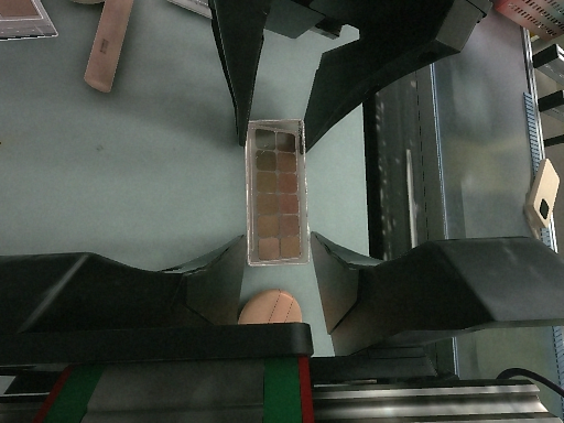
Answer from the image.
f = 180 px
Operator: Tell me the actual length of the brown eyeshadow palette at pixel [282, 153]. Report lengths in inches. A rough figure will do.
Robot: Looks like 5 inches.
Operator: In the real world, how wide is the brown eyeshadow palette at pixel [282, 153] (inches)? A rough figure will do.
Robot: Best guess: 2 inches.
